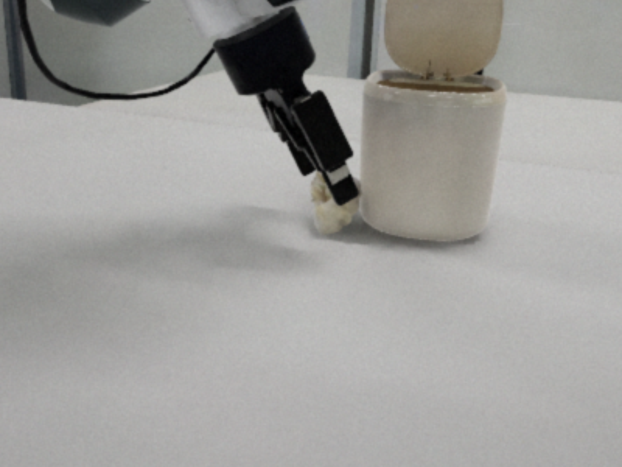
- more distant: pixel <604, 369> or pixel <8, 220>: pixel <8, 220>
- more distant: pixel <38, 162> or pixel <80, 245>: pixel <38, 162>
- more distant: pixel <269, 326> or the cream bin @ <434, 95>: the cream bin @ <434, 95>
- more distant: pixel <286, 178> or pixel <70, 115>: pixel <70, 115>
